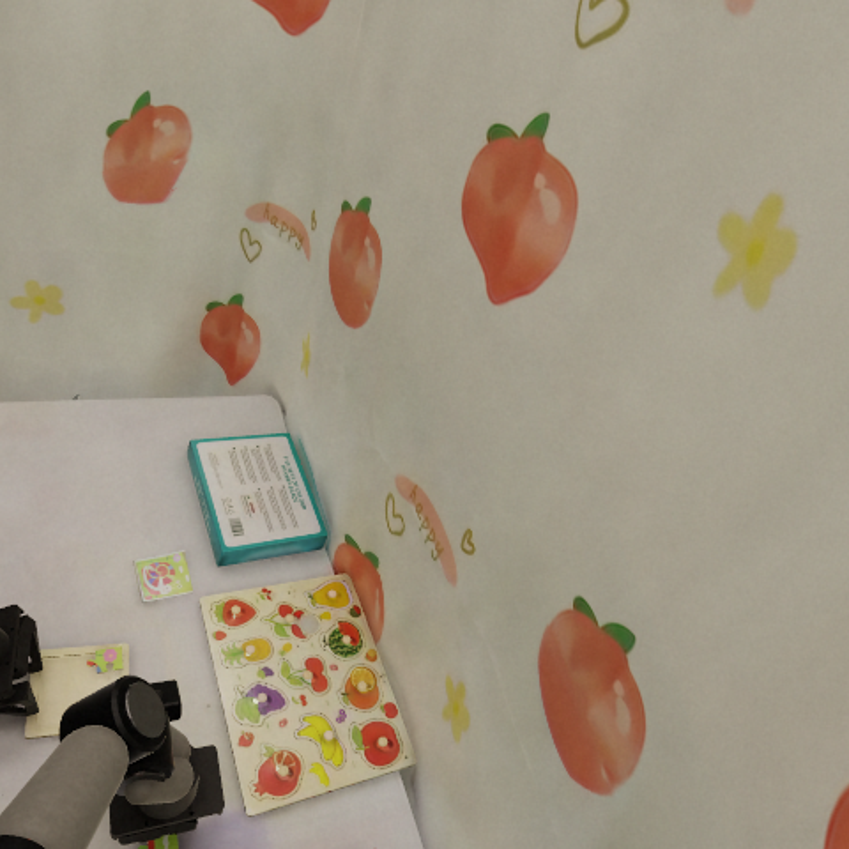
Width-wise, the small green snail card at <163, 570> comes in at 6.6 cm.
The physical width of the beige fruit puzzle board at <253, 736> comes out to 20.9 cm.
